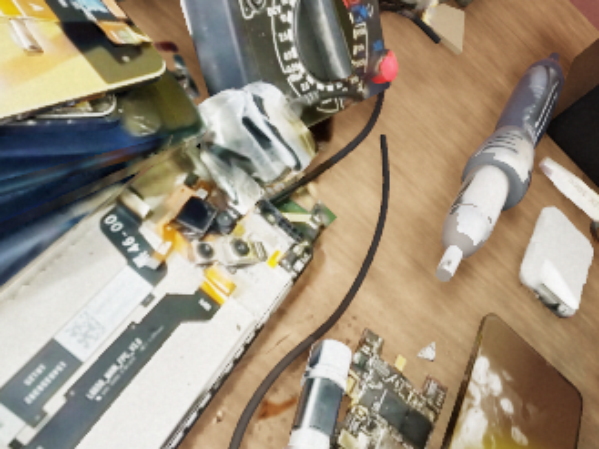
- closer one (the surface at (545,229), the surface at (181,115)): The surface at (181,115)
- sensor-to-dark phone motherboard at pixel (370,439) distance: 25.1 cm
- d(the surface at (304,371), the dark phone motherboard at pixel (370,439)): 3.6 cm
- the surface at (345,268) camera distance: 29.5 cm
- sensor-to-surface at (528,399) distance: 31.1 cm
